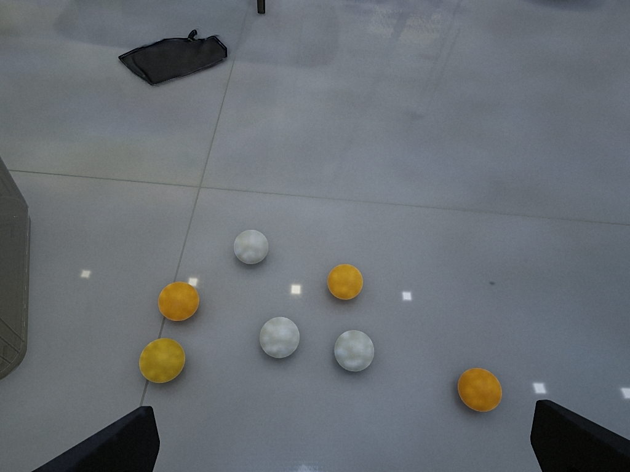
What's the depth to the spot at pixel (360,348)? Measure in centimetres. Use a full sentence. The distance from the camera to the spot at pixel (360,348) is 37.4 cm.
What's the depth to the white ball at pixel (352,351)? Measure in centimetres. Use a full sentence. The distance from the camera to the white ball at pixel (352,351) is 37.3 cm.
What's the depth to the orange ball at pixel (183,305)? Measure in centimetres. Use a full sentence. The distance from the camera to the orange ball at pixel (183,305) is 38.5 cm.
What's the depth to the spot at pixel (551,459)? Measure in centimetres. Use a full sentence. The distance from the camera to the spot at pixel (551,459) is 9.2 cm.
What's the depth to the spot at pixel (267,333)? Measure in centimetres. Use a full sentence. The distance from the camera to the spot at pixel (267,333) is 37.6 cm.
